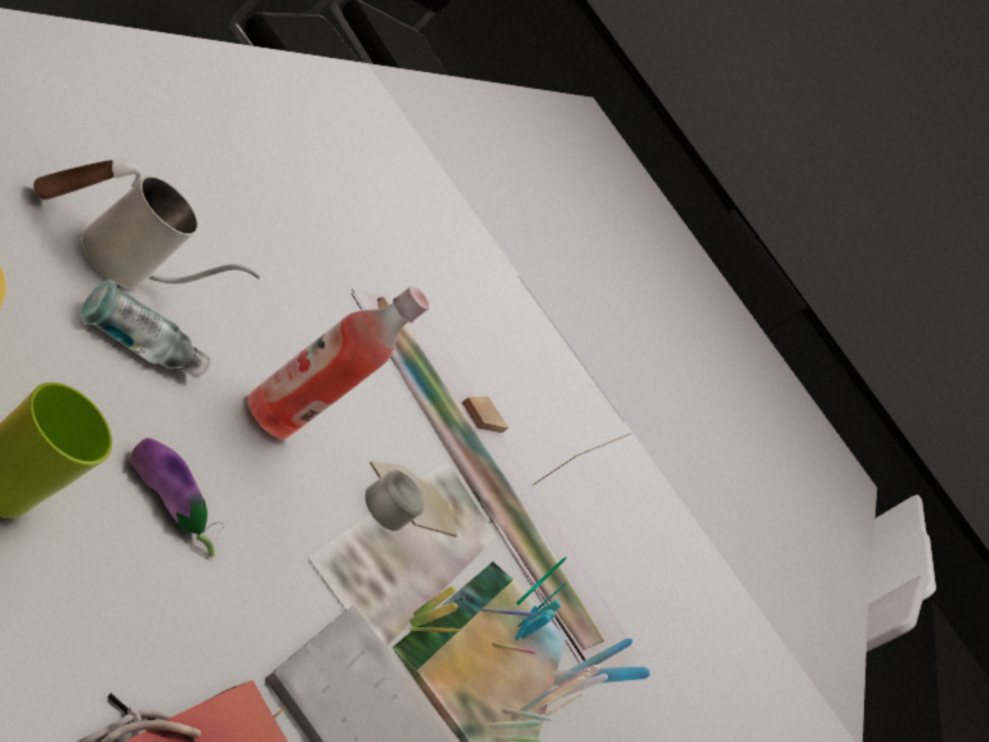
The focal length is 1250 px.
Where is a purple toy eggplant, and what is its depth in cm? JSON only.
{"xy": [166, 477], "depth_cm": 109.9}
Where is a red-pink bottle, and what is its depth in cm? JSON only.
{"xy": [354, 351], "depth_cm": 125.6}
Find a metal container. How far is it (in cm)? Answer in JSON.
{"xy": [135, 220], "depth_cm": 121.7}
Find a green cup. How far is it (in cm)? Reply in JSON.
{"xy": [44, 437], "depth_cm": 89.7}
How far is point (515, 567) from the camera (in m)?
1.599
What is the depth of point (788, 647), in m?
2.307
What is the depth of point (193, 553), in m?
1.105
